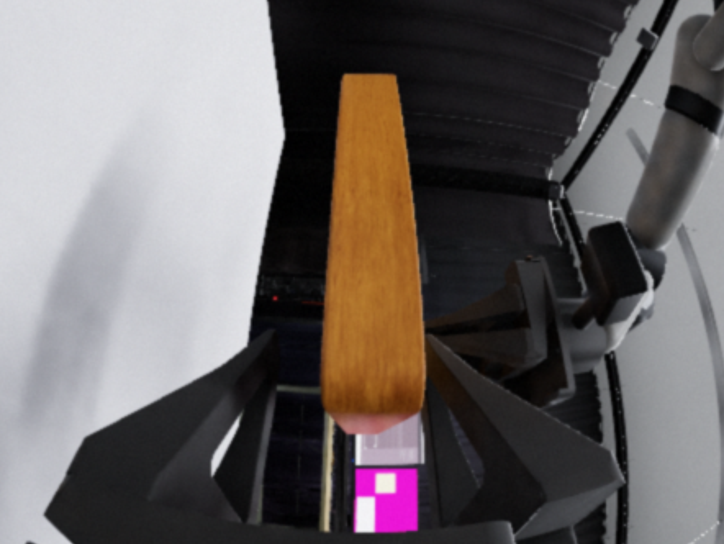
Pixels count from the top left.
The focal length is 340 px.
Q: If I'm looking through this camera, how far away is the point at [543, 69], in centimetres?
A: 134.5
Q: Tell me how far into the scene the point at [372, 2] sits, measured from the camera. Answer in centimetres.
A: 109.7
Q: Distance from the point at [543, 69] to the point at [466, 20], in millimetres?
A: 487
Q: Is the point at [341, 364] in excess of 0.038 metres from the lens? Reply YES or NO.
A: YES
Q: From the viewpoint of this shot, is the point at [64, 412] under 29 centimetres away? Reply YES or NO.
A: YES
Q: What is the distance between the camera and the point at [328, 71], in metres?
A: 1.355
